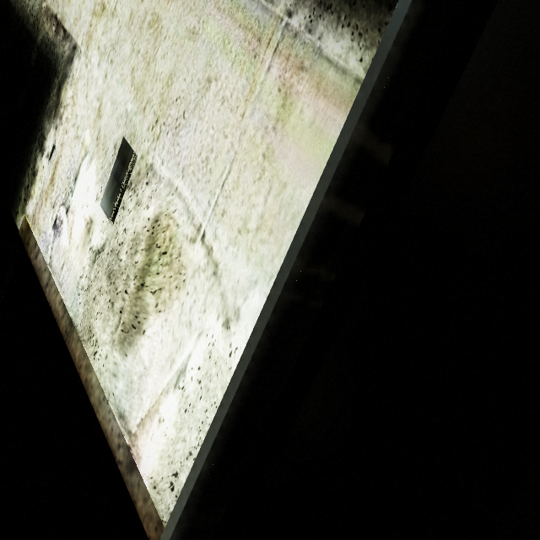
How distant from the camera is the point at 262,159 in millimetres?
1064

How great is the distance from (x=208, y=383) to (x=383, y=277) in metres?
0.293

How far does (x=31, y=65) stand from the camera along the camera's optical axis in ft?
5.987

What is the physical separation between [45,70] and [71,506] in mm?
809

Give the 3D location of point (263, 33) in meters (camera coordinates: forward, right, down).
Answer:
(1.097, -0.007, -0.274)

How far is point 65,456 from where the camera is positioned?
1.442 m

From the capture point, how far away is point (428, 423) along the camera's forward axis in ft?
2.731

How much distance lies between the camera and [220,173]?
1142 mm

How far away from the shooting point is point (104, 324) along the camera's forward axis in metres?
1.380

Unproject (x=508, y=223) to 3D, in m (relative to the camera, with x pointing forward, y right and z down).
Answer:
(0.782, 0.197, -0.039)

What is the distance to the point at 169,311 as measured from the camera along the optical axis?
121.1 cm

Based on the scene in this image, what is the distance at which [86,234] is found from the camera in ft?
4.858

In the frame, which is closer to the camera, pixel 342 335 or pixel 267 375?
pixel 342 335

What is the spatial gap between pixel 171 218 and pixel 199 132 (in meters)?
0.120

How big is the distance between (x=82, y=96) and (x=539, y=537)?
111.2 centimetres

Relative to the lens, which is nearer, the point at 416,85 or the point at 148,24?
the point at 416,85

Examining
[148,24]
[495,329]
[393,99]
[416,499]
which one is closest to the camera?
[495,329]
